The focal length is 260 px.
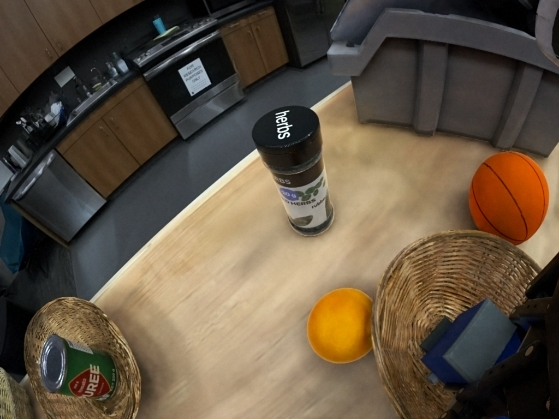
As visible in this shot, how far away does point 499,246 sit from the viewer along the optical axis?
14.8 centimetres

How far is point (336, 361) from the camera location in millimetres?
156

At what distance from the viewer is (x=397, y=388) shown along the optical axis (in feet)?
0.410

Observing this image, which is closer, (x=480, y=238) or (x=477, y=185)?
(x=480, y=238)

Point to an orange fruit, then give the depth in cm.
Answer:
(328, 333), 15.5 cm

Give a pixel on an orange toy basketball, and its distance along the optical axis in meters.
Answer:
(500, 202), 0.156 meters

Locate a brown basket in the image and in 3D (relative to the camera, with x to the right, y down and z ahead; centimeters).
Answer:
(130, 395), at (-12.2, 15.3, 14.5)

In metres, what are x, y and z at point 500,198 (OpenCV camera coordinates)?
(0.183, -0.009, 0.156)

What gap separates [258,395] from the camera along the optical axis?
18.2cm

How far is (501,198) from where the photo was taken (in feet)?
0.506

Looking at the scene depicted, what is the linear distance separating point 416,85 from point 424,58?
0.146ft

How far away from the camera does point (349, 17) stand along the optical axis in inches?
8.40

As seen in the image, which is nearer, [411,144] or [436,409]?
[436,409]

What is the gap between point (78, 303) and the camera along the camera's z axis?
0.704 feet

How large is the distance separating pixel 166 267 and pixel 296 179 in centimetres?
20.0

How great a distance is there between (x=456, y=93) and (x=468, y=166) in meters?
0.090

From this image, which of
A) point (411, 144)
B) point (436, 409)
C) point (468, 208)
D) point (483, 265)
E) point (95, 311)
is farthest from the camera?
point (411, 144)

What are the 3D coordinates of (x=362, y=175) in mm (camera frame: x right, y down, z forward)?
(97, -40, 286)

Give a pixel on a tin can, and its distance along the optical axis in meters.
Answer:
(57,365), 0.152 meters

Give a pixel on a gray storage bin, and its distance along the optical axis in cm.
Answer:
(409, 61), 22.3 cm

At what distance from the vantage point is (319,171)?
0.194 metres

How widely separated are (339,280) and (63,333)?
0.370 meters
